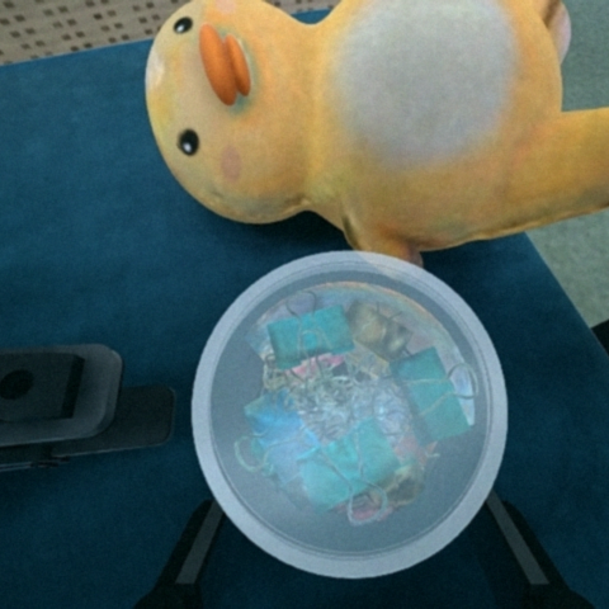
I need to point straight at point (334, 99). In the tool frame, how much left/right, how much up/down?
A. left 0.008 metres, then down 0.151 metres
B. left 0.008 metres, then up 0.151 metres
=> B
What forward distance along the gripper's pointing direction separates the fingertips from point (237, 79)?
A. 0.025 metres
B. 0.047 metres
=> A
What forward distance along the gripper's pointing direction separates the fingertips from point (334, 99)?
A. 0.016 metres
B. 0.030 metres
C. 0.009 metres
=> B
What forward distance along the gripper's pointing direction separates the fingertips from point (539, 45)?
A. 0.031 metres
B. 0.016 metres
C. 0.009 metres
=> A
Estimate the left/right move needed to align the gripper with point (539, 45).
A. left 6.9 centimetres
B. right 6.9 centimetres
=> B
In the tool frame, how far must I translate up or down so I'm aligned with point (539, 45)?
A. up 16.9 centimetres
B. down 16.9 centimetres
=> A
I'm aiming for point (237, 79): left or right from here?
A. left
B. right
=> A
